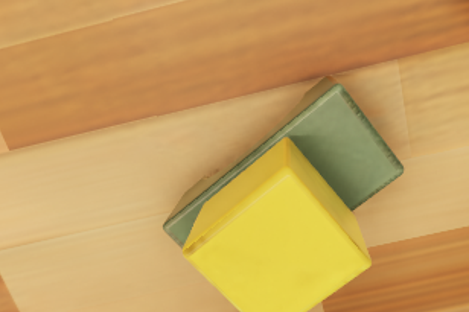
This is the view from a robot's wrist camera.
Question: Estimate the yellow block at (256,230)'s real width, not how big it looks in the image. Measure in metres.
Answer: 0.036 m

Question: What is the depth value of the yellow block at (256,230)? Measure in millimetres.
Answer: 90 mm

